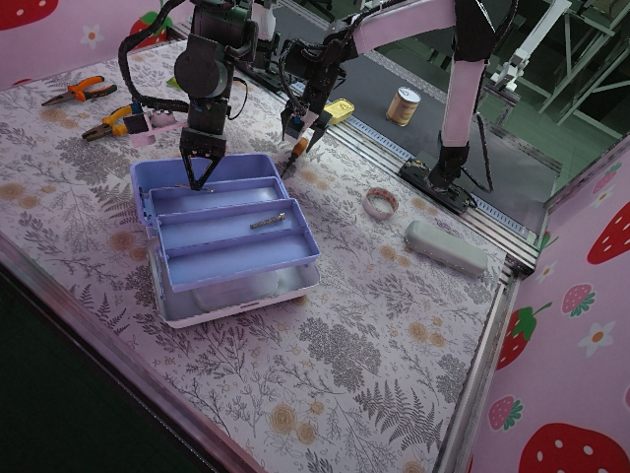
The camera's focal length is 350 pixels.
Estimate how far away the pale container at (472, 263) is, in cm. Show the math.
Physical size ~ 19.5 cm
Edge pixels: (405, 229), (487, 267)
Size in the image = sqrt((487 - 405)**2 + (267 - 229)**2) = 90 px
Depth = focal length * physical size / size in the image = 350 * 19.5 / 90 = 75.8 cm
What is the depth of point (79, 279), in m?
0.568
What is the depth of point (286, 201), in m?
0.621
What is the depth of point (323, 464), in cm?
50.9
